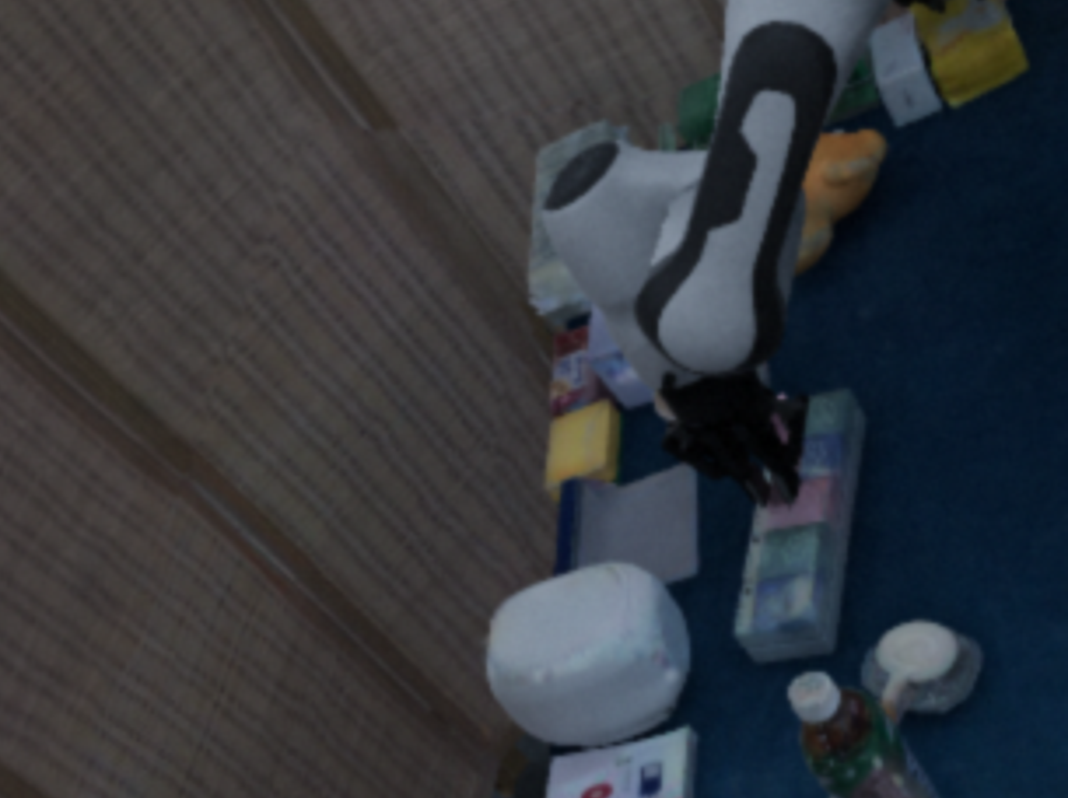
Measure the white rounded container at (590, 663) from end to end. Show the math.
Physical span ≈ 16.7 cm
Edges: (499, 703), (680, 612)
Apparent span = √((680 - 499)² + (703 - 612)²) = 203 px
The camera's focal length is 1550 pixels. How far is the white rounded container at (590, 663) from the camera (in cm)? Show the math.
Distance from the camera = focal length × physical span / apparent span = 1550 × 16.7 / 203 = 127.5 cm
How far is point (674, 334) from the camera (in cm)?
100.7
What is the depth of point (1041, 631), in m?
1.208
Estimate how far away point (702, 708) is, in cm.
131.3
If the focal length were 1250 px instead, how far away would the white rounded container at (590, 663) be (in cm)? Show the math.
Distance from the camera = focal length × physical span / apparent span = 1250 × 16.7 / 203 = 102.8 cm
